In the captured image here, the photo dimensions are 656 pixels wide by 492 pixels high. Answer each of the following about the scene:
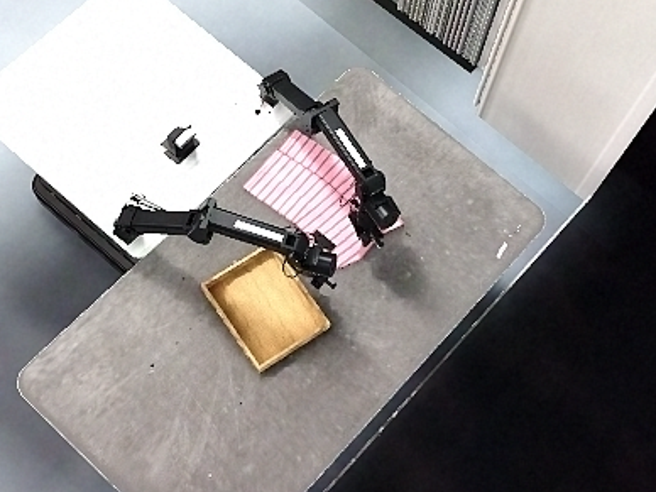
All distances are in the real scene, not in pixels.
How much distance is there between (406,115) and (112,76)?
886 millimetres

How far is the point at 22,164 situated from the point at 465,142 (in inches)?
66.30

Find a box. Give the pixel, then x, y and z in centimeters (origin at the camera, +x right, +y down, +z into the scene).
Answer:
(262, 286), at (-18.0, 11.3, 261.6)

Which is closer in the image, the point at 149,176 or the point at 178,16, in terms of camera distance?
the point at 149,176

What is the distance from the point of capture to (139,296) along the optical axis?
259.4 centimetres

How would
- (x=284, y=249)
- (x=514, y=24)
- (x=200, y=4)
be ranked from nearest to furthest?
(x=284, y=249) < (x=514, y=24) < (x=200, y=4)

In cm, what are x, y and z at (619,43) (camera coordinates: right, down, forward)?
(88.7, -61.7, 284.7)

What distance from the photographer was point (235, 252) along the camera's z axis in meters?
2.65

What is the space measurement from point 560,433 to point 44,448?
69.42 inches

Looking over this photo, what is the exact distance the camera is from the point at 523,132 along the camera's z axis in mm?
3573

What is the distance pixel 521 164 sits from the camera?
364.8 centimetres

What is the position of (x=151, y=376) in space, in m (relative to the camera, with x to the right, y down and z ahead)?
(-0.470, 0.347, 2.512)

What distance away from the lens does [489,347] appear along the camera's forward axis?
3364mm

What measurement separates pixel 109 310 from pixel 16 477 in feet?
3.01

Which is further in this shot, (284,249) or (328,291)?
(328,291)

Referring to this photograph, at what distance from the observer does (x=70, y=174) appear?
271.1 centimetres

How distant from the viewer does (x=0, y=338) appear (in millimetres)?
3300

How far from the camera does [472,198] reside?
2751mm
